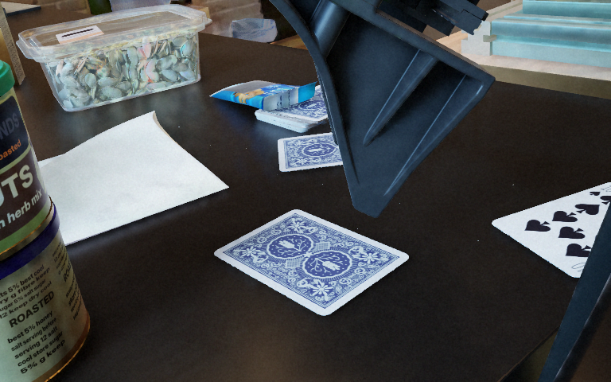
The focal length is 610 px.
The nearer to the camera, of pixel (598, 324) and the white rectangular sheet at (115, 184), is pixel (598, 324).
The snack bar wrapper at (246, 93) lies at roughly 54 cm from the camera.
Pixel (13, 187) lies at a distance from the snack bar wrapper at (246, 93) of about 33 cm.
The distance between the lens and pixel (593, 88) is 61 cm.
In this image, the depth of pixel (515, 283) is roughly 28 cm.
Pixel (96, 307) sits 30 cm from the camera.
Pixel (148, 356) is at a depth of 26 cm.
